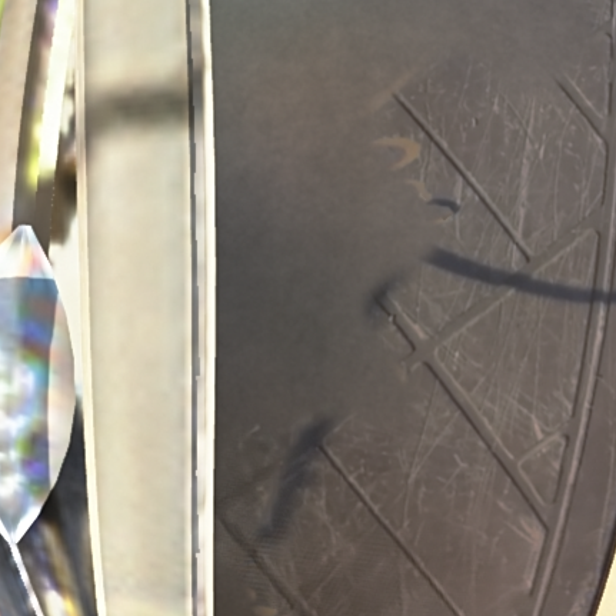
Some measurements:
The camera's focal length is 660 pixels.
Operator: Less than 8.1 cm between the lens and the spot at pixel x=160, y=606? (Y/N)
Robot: Y.
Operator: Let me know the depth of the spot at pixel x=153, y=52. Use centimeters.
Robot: Approx. 4.7 cm.
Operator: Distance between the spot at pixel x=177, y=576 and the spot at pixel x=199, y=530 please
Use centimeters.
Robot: Approx. 0.5 cm.
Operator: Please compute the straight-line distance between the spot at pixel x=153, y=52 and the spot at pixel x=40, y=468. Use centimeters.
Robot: Approx. 4.4 cm.
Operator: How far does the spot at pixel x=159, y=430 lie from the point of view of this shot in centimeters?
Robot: Approx. 5.1 cm.
